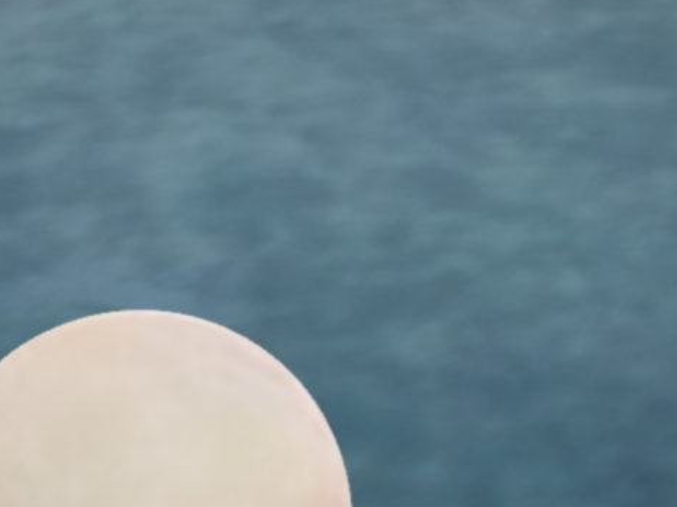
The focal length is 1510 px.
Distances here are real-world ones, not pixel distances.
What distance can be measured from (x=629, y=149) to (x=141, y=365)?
23.1 cm

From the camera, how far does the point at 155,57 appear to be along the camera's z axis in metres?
0.439

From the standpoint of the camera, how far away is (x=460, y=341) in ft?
1.052

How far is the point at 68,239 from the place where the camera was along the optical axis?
0.347m

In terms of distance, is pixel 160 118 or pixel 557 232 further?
pixel 160 118

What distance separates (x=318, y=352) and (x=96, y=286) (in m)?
0.054

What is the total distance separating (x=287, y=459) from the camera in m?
0.202

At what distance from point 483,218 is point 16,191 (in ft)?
0.371

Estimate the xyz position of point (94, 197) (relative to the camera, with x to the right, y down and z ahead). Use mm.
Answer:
(-59, -14, 365)

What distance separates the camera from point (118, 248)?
1.132ft

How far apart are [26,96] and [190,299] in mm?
112

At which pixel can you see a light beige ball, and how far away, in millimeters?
(174, 468), 192 millimeters

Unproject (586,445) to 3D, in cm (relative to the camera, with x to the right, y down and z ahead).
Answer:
(4.7, 3.7, 29.2)

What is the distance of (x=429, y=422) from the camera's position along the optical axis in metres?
0.295

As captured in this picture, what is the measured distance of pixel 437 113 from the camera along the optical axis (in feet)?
1.366

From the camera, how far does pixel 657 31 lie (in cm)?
47.5
